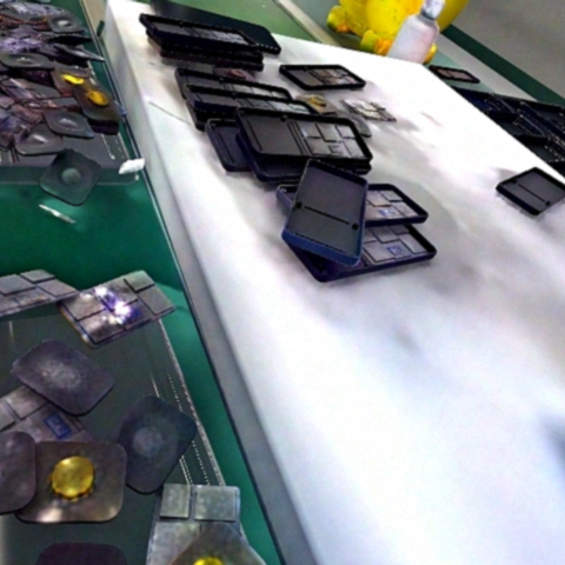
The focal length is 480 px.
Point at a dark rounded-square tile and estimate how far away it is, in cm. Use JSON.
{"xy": [59, 361], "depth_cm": 27.1}
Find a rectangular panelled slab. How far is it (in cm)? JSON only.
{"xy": [132, 301], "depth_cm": 31.5}
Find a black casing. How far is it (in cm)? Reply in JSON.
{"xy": [530, 184], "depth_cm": 56.8}
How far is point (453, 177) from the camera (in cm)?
52.4
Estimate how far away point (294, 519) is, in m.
0.213
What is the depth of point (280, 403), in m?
0.244
